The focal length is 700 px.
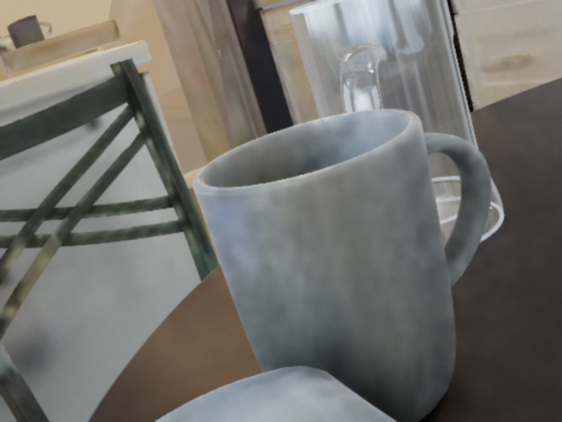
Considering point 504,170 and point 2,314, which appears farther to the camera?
point 2,314

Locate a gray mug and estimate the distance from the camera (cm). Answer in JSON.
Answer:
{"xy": [344, 250], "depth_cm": 22.9}

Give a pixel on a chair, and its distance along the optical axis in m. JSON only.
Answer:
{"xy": [195, 235], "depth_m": 1.170}

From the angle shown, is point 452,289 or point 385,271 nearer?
point 385,271

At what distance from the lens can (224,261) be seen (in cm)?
25.4

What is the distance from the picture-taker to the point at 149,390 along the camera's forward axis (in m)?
0.353

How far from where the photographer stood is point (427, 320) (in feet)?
0.816

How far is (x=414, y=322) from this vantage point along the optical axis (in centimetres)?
24.5

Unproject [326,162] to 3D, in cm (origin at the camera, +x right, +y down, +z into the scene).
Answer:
(2.0, -2.1, 30.5)

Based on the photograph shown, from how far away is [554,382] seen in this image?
265mm

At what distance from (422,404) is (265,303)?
71mm

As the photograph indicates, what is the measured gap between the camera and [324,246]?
0.228m

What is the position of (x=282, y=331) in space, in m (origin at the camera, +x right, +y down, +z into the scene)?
(0.001, 0.042, 0.245)

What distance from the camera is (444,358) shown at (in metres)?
0.260

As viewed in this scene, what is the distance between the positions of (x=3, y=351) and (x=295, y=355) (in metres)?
0.758

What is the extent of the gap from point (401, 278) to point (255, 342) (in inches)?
2.44

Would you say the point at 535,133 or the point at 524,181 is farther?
the point at 535,133

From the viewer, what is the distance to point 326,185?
222mm

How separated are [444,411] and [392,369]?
39mm
